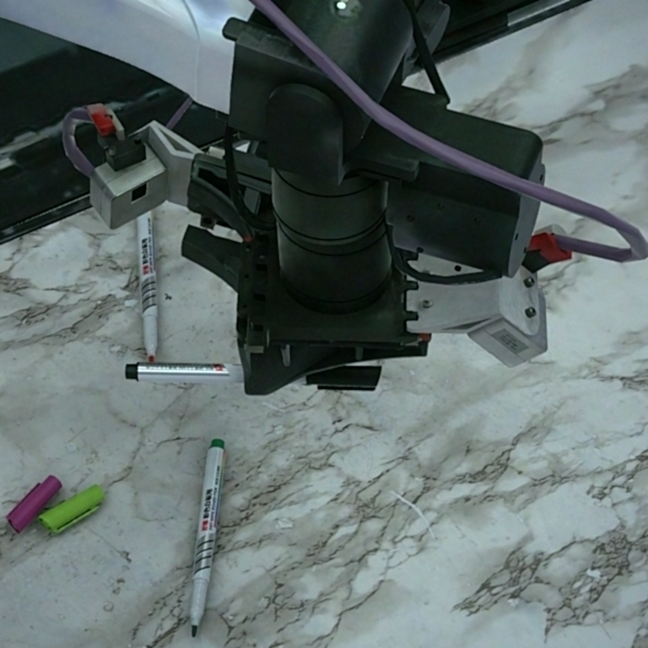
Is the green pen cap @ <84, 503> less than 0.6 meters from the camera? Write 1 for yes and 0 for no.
0
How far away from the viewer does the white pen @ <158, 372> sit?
1.16 meters
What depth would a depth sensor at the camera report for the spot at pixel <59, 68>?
1.49 meters
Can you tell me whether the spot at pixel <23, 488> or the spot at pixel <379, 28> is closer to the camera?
the spot at pixel <379, 28>
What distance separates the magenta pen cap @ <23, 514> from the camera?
1.27 meters
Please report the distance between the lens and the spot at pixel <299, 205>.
1.00 meters
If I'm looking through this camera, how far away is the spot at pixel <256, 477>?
1.31 meters
